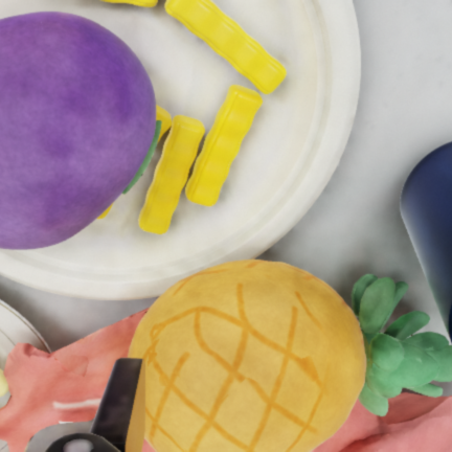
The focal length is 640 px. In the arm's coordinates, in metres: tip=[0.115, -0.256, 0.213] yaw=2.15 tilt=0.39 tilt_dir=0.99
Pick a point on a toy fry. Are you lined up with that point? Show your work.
Toy fry: pixel (206, 183)
Going straight down, the gripper lands at: (229, 162)
Offset right in the image ≈ -0.011 m
Offset up in the image ≈ -0.005 m
Image right, in the arm's axes = (cos(yaw), sin(yaw)) = (cos(2.15), sin(2.15)) = (-0.547, 0.837)
Image up, in the arm's axes = (-sin(yaw), cos(yaw)) = (-0.837, -0.547)
Move = offset right × image right + offset up × image up = -0.011 × (-0.547, 0.837) + (-0.005) × (-0.837, -0.547) = (0.010, -0.006) m
Goal = tip + move = (0.115, -0.256) + (0.010, -0.006) = (0.125, -0.262) m
Distance to move = √(0.010² + (-0.006)²) = 0.012 m
Lined up (within 0.02 m)? 0.012 < 0.02, so yes
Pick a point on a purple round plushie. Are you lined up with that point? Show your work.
Purple round plushie: pixel (41, 115)
Going straight down, the gripper lands at: (229, 162)
Offset right in the image ≈ -0.069 m
Offset up in the image ≈ 0.048 m
Image right, in the arm's axes = (cos(yaw), sin(yaw)) = (cos(2.15), sin(2.15)) = (-0.547, 0.837)
Image up, in the arm's axes = (-sin(yaw), cos(yaw)) = (-0.837, -0.547)
Move = offset right × image right + offset up × image up = -0.069 × (-0.547, 0.837) + 0.048 × (-0.837, -0.547) = (-0.002, -0.084) m
Goal = tip + move = (0.115, -0.256) + (-0.002, -0.084) = (0.113, -0.340) m
Distance to move = √((-0.002)² + (-0.084)²) = 0.084 m
Lined up (within 0.02 m)? 0.084 ≥ 0.02, so no
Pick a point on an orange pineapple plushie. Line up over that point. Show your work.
Orange pineapple plushie: pixel (308, 361)
Going straight down, the gripper lands at: (229, 162)
Offset right in the image ≈ 0.018 m
Offset up in the image ≈ -0.044 m
Image right, in the arm's axes = (cos(yaw), sin(yaw)) = (cos(2.15), sin(2.15)) = (-0.547, 0.837)
Image up, in the arm's axes = (-sin(yaw), cos(yaw)) = (-0.837, -0.547)
Move = offset right × image right + offset up × image up = 0.018 × (-0.547, 0.837) + (-0.044) × (-0.837, -0.547) = (0.027, 0.039) m
Goal = tip + move = (0.115, -0.256) + (0.027, 0.039) = (0.142, -0.217) m
Distance to move = √(0.027² + 0.039²) = 0.047 m
Lined up already (within 0.02 m)? 0.047 ≥ 0.02, so no
